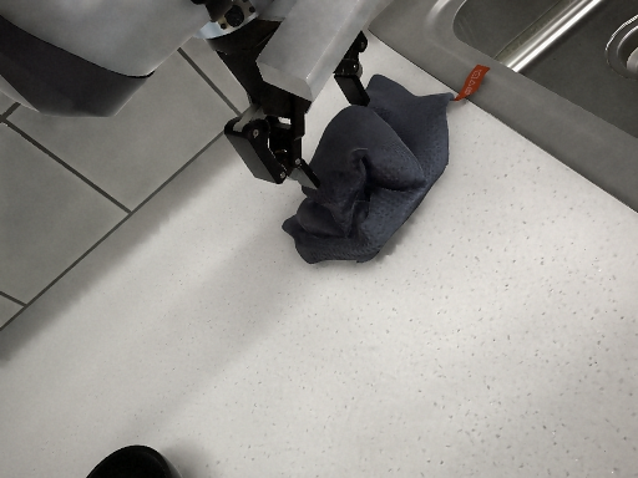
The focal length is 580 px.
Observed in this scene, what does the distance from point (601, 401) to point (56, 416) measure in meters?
0.564

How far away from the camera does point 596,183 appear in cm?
45.6

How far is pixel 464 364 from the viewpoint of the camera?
43.6 cm

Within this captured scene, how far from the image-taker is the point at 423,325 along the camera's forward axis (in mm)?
472

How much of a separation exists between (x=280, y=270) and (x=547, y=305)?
26.5 centimetres

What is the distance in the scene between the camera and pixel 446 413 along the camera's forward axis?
0.423 metres

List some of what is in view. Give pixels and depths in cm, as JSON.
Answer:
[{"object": "dark cloth", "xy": [378, 159], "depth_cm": 50.4}]

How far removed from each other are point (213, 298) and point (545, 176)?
1.152ft

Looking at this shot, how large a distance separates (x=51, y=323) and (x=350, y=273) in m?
0.450

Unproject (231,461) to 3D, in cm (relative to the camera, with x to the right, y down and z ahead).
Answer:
(-7.5, 19.1, 50.1)

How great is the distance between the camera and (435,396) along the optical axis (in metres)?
0.435

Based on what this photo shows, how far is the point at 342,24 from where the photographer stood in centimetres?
33.1

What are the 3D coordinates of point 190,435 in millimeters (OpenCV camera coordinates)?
(-120, 182, 541)

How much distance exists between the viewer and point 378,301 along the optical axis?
508 millimetres

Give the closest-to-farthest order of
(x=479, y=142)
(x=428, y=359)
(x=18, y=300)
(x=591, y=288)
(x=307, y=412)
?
(x=591, y=288), (x=428, y=359), (x=307, y=412), (x=479, y=142), (x=18, y=300)

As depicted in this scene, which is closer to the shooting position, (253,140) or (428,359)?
(253,140)

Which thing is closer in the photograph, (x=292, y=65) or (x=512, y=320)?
(x=292, y=65)

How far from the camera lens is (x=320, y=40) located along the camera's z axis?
12.96 inches
